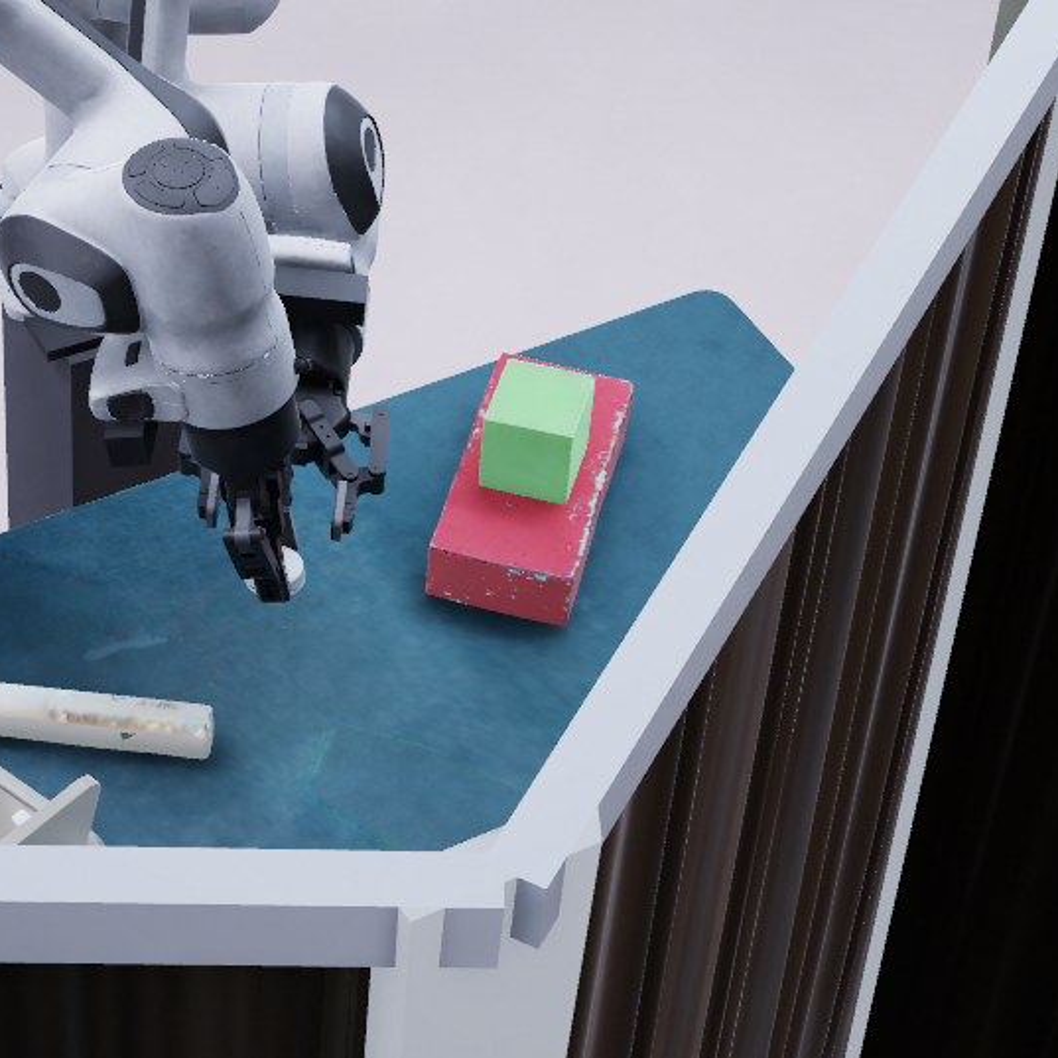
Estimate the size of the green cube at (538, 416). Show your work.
True size ≈ 9.9 cm
Opposite edges: (522, 494), (549, 366)
Size in pixels = √((549 − 522)² + (494 − 366)²) = 131 px
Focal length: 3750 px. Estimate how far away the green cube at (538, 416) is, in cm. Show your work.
Distance from the camera = focal length × true size / size in pixels = 3750 × 9.9 / 131 = 283.4 cm
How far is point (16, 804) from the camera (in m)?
2.440
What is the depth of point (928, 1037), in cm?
225.8
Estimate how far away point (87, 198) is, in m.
2.304
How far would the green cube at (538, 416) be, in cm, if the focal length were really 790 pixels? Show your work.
Distance from the camera = focal length × true size / size in pixels = 790 × 9.9 / 131 = 59.7 cm
